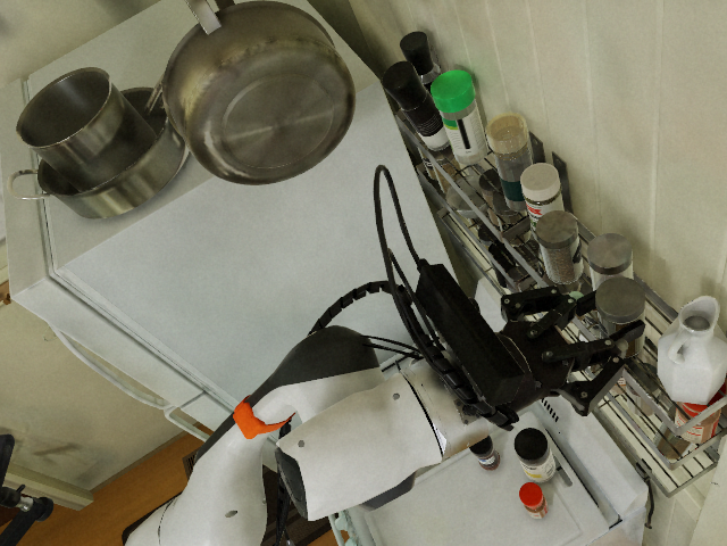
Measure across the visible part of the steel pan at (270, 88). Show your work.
Physical size ≈ 25.0 cm
Edges: (162, 92), (355, 92)
Size in pixels = 355 − 162 = 193 px
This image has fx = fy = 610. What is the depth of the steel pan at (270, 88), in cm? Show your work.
Distance = focal length × physical size / size in pixels = 610 × 25.0 / 193 = 79.0 cm
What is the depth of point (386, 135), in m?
1.17
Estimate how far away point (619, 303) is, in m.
0.57
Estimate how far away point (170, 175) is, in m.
1.07
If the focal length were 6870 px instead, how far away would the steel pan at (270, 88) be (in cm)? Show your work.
Distance = focal length × physical size / size in pixels = 6870 × 25.0 / 193 = 889.9 cm
